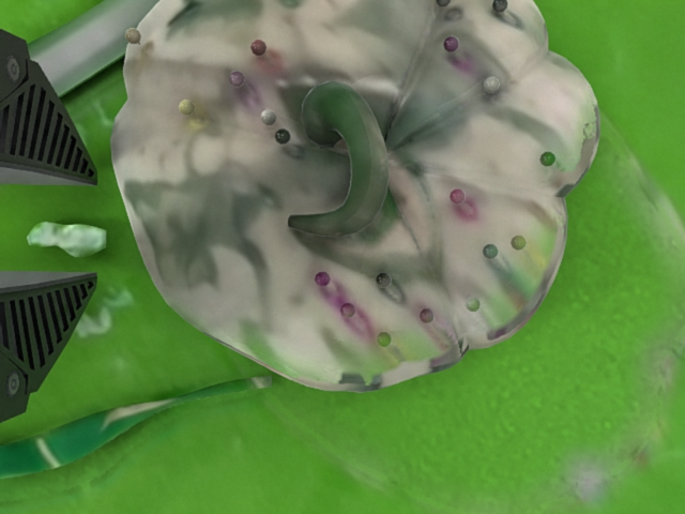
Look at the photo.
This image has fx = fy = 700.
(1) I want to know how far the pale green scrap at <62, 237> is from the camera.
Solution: 21.1 centimeters
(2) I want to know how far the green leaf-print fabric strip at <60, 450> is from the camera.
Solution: 21.2 centimeters
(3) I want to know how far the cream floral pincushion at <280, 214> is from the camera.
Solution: 16.1 centimeters
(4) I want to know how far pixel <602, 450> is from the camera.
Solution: 22.4 centimeters
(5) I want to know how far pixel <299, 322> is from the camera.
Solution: 16.4 centimeters
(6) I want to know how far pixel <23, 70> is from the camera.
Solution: 15.6 centimeters
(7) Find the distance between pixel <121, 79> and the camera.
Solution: 21.5 centimeters
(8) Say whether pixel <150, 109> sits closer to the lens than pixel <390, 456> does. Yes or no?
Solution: Yes
